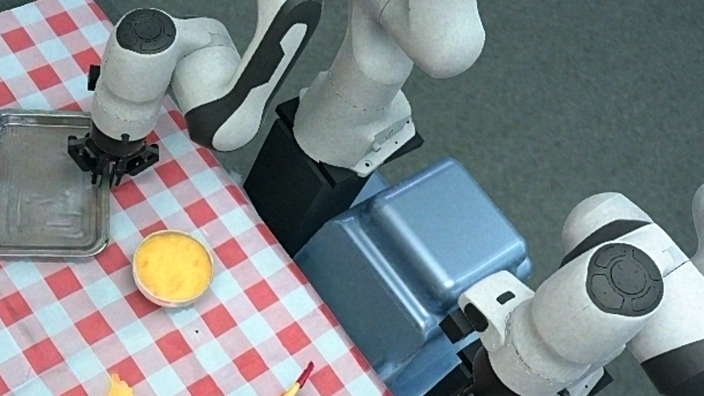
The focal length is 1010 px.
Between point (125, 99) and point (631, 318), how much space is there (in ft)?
2.222

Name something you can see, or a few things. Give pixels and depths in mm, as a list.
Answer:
- yellow food [166, 278]: 1404 mm

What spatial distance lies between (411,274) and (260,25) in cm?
60.1

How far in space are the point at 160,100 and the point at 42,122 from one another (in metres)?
0.305

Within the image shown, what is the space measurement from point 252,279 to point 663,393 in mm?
705

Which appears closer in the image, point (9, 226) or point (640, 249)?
point (640, 249)

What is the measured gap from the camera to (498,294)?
1.008m

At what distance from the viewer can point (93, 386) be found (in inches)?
52.40

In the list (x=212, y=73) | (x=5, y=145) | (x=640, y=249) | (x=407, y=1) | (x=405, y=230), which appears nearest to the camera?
(x=640, y=249)

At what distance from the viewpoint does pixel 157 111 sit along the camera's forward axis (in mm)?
1295

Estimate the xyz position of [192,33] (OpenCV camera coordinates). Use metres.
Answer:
(-0.196, -0.203, 1.240)

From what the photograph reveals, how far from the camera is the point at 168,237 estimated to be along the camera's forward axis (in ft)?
4.716

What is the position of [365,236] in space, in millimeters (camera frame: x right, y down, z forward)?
(22, 64, 1671)

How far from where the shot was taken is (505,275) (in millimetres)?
1030

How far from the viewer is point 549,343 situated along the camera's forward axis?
3.011 ft

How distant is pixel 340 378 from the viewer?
1.466m

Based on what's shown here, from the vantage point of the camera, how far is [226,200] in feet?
5.101

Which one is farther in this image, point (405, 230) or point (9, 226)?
point (405, 230)
